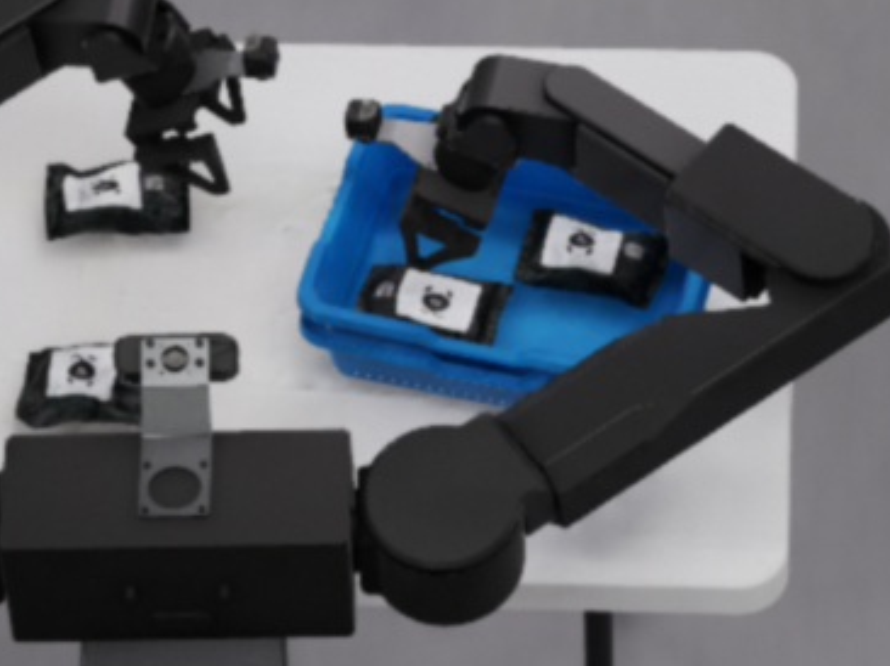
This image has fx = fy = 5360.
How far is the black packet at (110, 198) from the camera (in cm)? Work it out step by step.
True size ~ 12.5 cm
Opposite edges: (43, 201), (189, 196)
Apparent size = sqrt((189 - 43)**2 + (201 - 196)**2) = 146 px
Distance from the camera = focal length * true size / apparent size = 5360 * 12.5 / 146 = 458.9 cm
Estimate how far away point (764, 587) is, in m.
4.320
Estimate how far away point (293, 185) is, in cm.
460.6
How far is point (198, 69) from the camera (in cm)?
435.6
